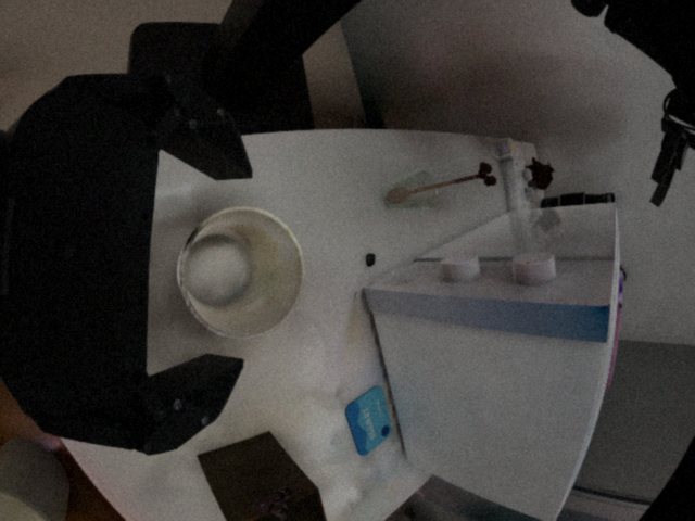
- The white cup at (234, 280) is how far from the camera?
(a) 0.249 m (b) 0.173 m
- (a) 0.249 m
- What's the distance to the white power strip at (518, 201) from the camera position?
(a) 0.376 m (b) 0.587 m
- (b) 0.587 m
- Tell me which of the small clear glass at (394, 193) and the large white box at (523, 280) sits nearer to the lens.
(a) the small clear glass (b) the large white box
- (b) the large white box
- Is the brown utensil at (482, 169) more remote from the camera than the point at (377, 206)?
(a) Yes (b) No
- (b) No
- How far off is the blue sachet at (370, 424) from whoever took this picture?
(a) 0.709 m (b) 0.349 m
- (b) 0.349 m
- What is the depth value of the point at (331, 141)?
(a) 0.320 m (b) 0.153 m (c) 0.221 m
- (a) 0.320 m
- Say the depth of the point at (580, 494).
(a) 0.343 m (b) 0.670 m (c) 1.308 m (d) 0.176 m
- (a) 0.343 m
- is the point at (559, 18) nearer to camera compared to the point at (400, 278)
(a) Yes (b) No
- (b) No
